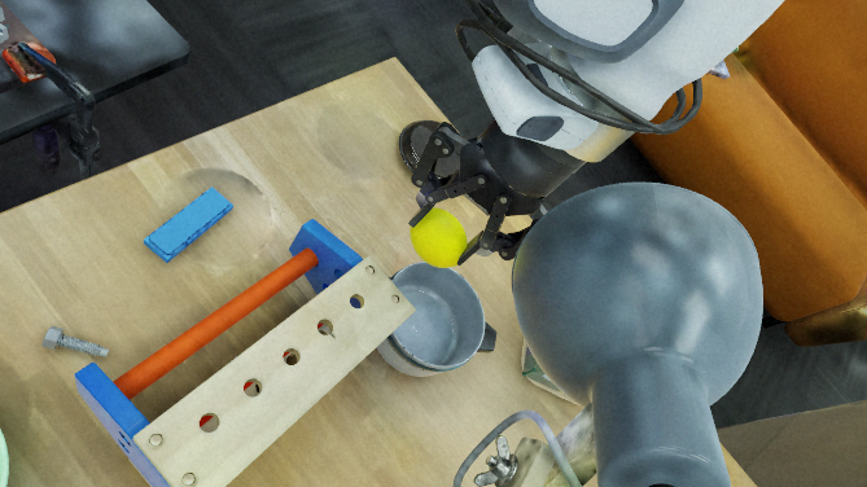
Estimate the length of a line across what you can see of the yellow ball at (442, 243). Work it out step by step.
Real size ≈ 5.3 cm
Edge pixels: (421, 219), (457, 260)
Size in the image = √((457 − 421)² + (260 − 219)²) = 55 px
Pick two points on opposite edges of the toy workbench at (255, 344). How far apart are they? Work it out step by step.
Real size ≈ 25.3 cm
Edge pixels: (124, 452), (362, 257)
Size in the image = √((362 − 124)² + (452 − 257)²) = 308 px
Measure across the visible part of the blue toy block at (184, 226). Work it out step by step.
Real size ≈ 9.5 cm
Edge pixels: (154, 252), (222, 195)
Size in the image = √((222 − 154)² + (252 − 195)²) = 89 px
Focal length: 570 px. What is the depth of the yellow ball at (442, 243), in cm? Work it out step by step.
Depth = focal length × real size / size in the image = 570 × 5.3 / 55 = 54.9 cm
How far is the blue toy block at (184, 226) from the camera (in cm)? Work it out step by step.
Depth = focal length × real size / size in the image = 570 × 9.5 / 89 = 60.8 cm
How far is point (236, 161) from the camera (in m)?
0.669
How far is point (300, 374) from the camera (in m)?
0.469
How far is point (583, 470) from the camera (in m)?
0.298
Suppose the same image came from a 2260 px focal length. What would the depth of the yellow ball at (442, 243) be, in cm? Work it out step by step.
Depth = focal length × real size / size in the image = 2260 × 5.3 / 55 = 217.8 cm
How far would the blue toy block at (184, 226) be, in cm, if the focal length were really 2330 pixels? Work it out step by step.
Depth = focal length × real size / size in the image = 2330 × 9.5 / 89 = 248.7 cm
